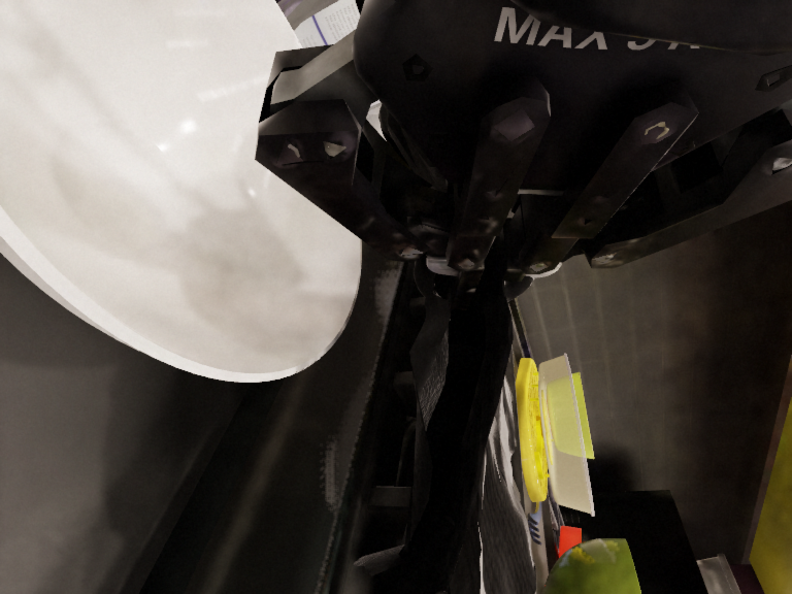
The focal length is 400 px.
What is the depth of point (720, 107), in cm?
7.5
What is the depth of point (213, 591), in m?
0.141
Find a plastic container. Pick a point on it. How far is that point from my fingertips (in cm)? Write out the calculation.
Where the fingertips would meet: pixel (473, 288), depth ≈ 17.2 cm
Plastic container: pixel (564, 417), depth ≈ 44.5 cm
Forward = object depth − fingertip depth = 44.5 − 17.2 = 27.3 cm
Right of the fingertips ≈ 15.3 cm
Down from the fingertips ≈ 13.6 cm
Straight-line distance = √(forward² + right² + down²) = √(27.3² + 15.3² + 13.6²) = 34.1 cm
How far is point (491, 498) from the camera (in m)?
0.219
